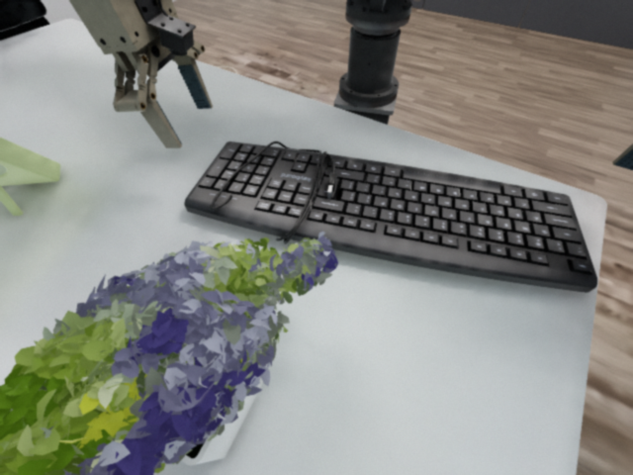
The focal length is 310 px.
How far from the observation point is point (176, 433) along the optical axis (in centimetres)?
12.4

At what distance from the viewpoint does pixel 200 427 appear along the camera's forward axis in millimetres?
130

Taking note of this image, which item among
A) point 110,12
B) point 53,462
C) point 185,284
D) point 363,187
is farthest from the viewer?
point 363,187

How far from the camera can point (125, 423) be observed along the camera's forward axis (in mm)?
124

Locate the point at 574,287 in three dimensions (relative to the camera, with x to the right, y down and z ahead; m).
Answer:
(0.249, 0.048, 0.297)

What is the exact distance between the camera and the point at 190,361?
0.443ft

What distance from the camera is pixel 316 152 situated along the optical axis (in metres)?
0.424

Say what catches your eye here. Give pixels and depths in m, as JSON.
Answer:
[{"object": "potted purple flowers", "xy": [149, 384], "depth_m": 0.123}, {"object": "light green desk fan", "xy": [27, 164], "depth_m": 0.369}]

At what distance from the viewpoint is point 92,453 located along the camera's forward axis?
0.377ft

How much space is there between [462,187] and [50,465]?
40.4 cm

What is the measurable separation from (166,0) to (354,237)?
30.5 cm

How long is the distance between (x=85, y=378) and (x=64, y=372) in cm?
2.2

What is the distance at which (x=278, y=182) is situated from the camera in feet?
1.242

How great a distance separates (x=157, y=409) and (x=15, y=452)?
0.052 metres

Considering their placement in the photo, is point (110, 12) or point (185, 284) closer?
point (185, 284)

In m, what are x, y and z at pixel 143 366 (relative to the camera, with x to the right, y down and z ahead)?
(-0.071, 0.053, 0.126)

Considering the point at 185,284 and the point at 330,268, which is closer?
the point at 185,284

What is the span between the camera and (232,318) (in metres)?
0.151
